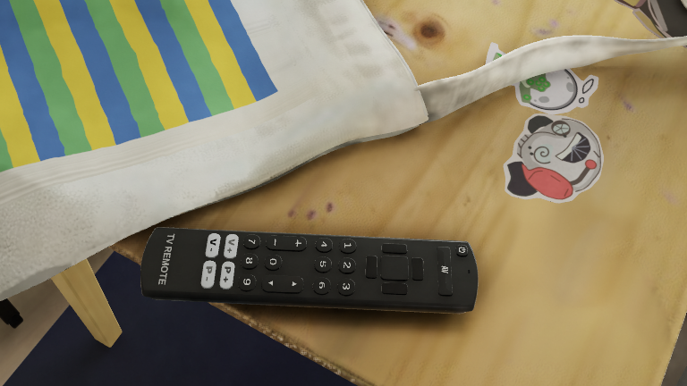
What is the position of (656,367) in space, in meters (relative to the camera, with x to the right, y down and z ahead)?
(0.145, 0.081, 0.359)

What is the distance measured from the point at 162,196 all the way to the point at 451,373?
0.16 meters

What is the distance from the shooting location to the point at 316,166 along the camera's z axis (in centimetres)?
41.0

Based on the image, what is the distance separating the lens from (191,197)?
1.261 ft

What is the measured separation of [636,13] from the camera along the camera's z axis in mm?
473

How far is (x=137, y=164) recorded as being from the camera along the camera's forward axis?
396mm

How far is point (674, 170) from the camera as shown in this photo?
416mm

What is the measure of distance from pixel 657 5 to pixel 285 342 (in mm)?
309

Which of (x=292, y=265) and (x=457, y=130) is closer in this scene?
(x=292, y=265)

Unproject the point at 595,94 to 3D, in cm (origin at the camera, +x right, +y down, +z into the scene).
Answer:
(14.3, -5.6, 44.1)

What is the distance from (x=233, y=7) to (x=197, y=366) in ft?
1.77

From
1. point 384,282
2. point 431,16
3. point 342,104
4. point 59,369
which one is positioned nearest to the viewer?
point 384,282

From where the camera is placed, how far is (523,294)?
0.38 metres

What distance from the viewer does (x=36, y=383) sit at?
873 millimetres

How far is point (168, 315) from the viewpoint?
0.92m

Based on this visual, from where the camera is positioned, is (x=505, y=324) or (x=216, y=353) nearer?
(x=505, y=324)
